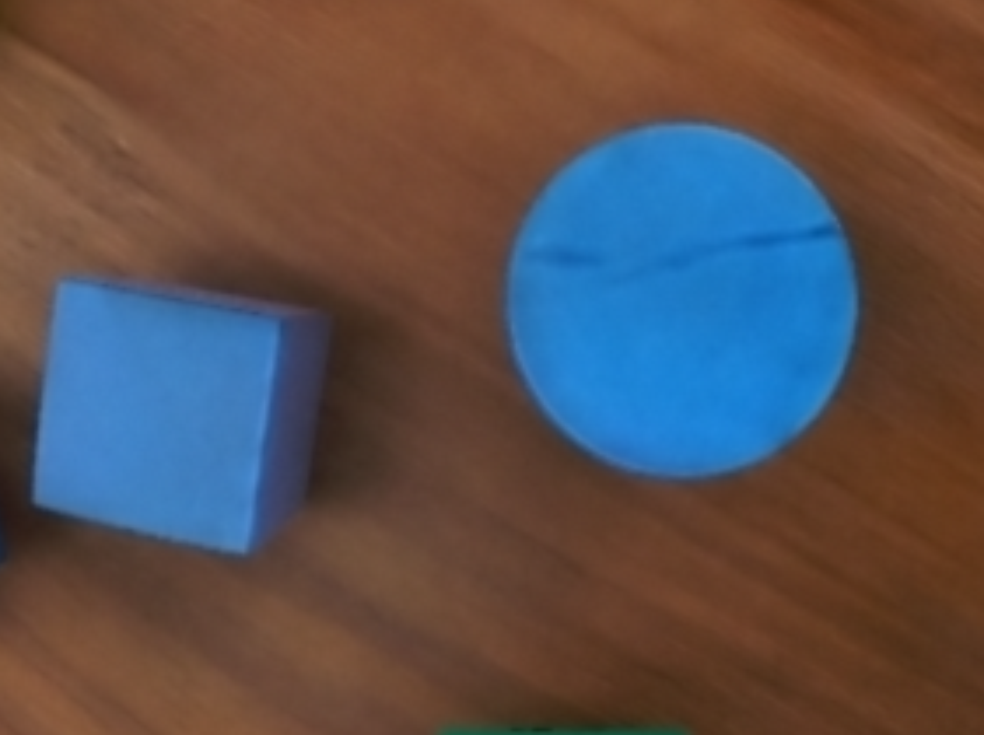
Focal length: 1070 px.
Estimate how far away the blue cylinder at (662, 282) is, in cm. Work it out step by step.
Physical size ≈ 2.9 cm
Endpoints: (557, 177), (807, 426)
Apparent size = √((807 − 557)² + (426 − 177)²) = 353 px
Depth = focal length × physical size ÷ apparent size = 1070 × 2.9 ÷ 353 = 8.8 cm
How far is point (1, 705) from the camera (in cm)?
14.8
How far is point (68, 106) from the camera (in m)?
0.151
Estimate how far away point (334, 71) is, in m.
0.151
